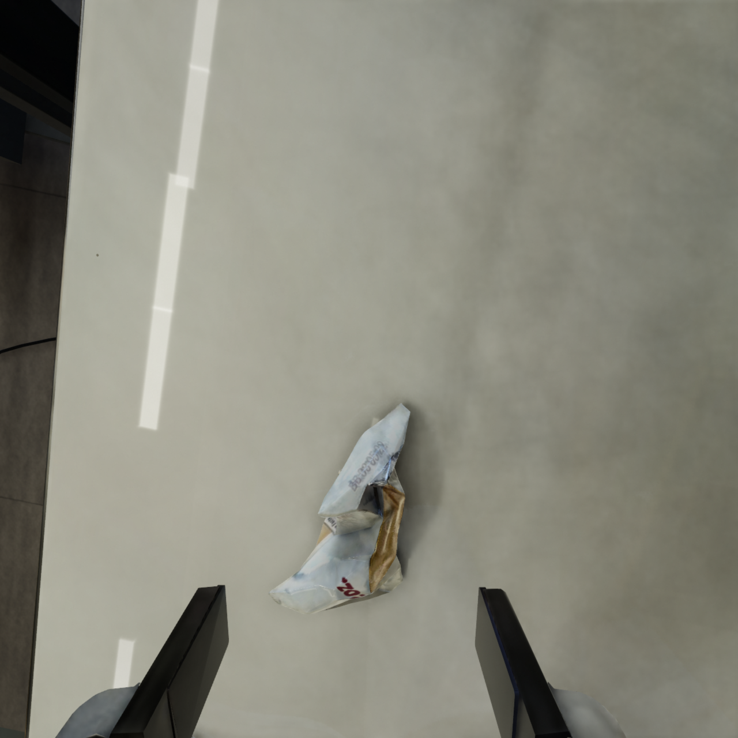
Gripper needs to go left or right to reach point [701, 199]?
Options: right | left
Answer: right
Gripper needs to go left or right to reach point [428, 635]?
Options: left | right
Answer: right
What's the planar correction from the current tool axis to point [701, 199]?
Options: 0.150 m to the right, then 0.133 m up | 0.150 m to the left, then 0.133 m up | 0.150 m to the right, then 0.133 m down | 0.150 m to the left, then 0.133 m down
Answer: 0.150 m to the right, then 0.133 m up
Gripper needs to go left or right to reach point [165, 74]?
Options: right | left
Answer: left
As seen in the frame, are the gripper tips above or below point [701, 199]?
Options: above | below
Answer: below
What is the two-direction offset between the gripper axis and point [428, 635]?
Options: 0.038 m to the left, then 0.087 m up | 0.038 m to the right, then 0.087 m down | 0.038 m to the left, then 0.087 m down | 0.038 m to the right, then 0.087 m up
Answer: 0.038 m to the right, then 0.087 m down
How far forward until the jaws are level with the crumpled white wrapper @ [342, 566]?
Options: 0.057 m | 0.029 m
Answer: 0.029 m
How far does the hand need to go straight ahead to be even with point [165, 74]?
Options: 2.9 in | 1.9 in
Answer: 2.9 in
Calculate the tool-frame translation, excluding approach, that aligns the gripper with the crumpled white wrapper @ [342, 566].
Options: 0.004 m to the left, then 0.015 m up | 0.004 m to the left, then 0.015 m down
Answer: 0.004 m to the left, then 0.015 m down
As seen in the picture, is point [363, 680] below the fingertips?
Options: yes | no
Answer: yes
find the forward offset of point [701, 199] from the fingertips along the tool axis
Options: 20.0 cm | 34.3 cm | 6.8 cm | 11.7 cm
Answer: 6.8 cm
